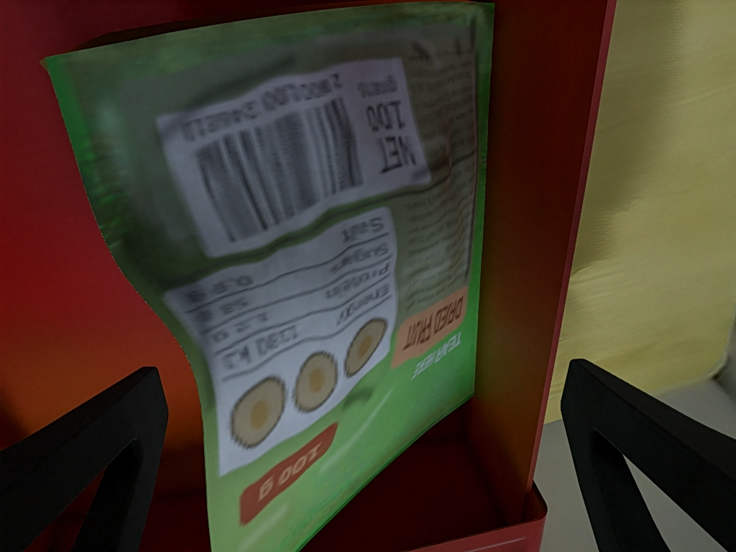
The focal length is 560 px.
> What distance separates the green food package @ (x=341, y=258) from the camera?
About 5.3 inches.
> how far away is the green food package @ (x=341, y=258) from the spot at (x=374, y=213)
About 0.5 inches.
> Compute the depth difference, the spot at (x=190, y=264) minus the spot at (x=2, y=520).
About 1.6 inches.
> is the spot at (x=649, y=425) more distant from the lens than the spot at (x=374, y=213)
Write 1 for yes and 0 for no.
0
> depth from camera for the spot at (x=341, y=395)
About 6.2 inches.
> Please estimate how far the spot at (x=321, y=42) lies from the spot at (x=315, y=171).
About 1.1 inches.
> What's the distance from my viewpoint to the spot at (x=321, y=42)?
About 4.7 inches.
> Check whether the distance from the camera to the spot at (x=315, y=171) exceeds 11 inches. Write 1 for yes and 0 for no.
0
